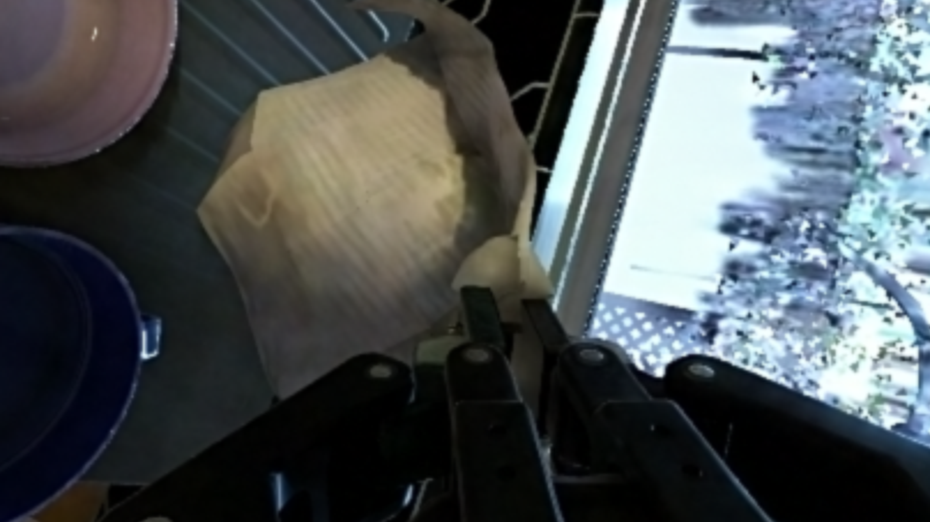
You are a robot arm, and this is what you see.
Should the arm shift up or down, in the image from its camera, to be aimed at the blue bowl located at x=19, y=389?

down

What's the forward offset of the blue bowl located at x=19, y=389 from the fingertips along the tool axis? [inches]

3.0 inches

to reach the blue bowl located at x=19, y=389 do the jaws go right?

no

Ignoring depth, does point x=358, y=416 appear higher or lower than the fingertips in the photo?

lower

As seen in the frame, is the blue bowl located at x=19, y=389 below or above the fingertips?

below

